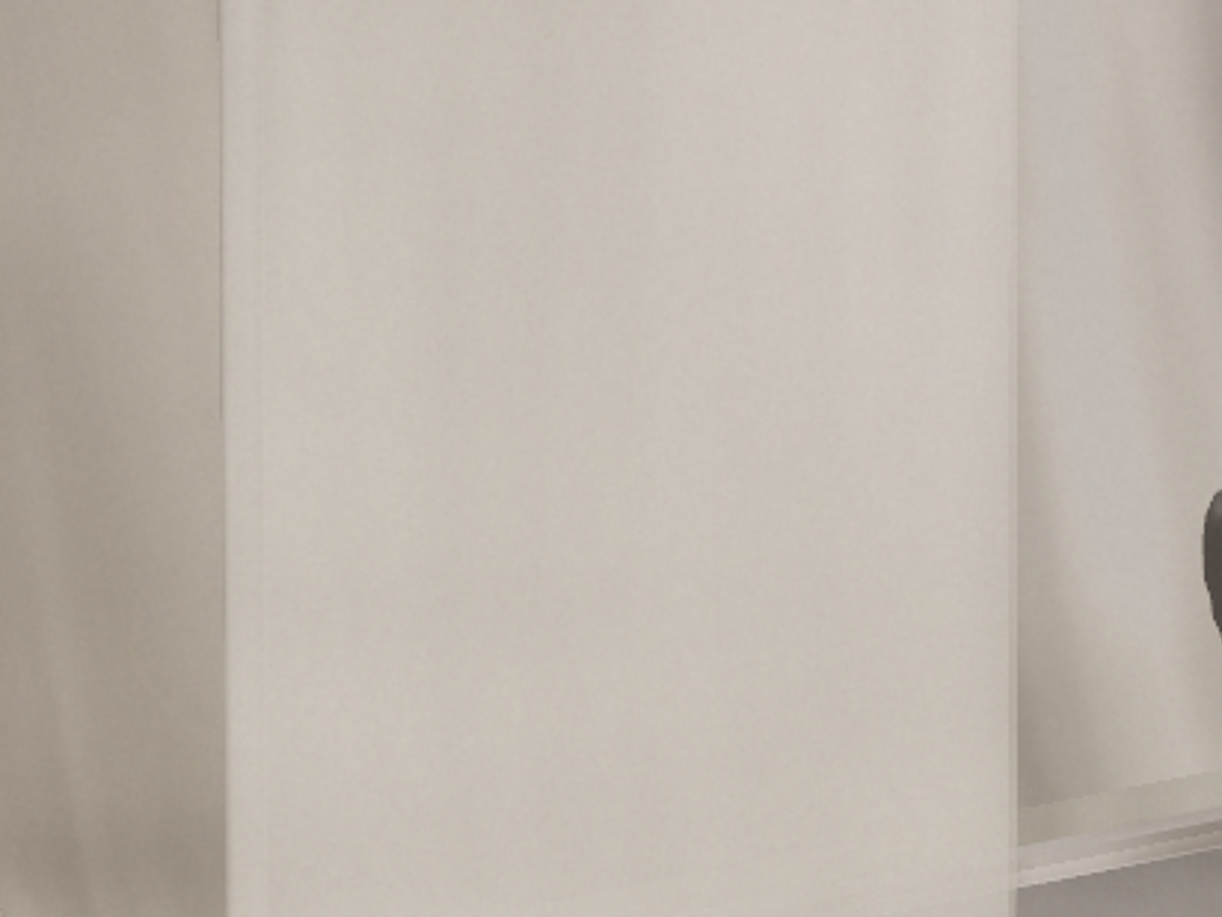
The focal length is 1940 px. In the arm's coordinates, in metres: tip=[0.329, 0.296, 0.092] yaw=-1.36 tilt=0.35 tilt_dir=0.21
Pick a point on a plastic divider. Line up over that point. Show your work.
Plastic divider: pixel (665, 227)
Going straight down, the gripper lands at: (574, 440)
Error right in the picture ≈ 0.006 m
Error up in the picture ≈ 0.015 m
Picture right, in the arm's axes = (cos(yaw), sin(yaw)) = (cos(-1.36), sin(-1.36)) = (0.209, -0.978)
Picture up, in the arm's axes = (-sin(yaw), cos(yaw)) = (0.978, 0.209)
Move = error right × picture right + error up × picture up = 0.006 × (0.209, -0.978) + 0.015 × (0.978, 0.209) = (0.016, -0.003) m
Goal = tip + move = (0.329, 0.296) + (0.016, -0.003) = (0.345, 0.293) m
Length of the move = √(0.016² + (-0.003)²) = 0.016 m
Lined up already (within 0.02 m)? 0.016 < 0.02, so yes
